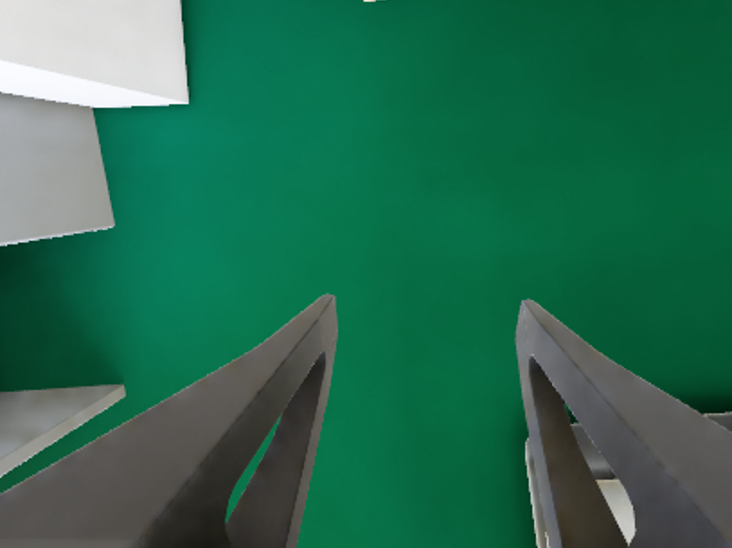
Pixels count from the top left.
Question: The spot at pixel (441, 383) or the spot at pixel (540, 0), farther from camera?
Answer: The spot at pixel (441, 383).

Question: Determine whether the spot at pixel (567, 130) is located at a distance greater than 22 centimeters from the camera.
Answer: Yes.

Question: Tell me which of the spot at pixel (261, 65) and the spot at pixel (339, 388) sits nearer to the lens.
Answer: The spot at pixel (261, 65).

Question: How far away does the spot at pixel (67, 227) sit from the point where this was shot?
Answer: About 54.0 centimeters.

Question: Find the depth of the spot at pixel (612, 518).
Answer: About 8.7 centimeters.

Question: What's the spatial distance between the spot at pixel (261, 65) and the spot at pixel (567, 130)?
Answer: About 36.2 centimeters.

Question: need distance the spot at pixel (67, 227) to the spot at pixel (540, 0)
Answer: About 58.3 centimeters.

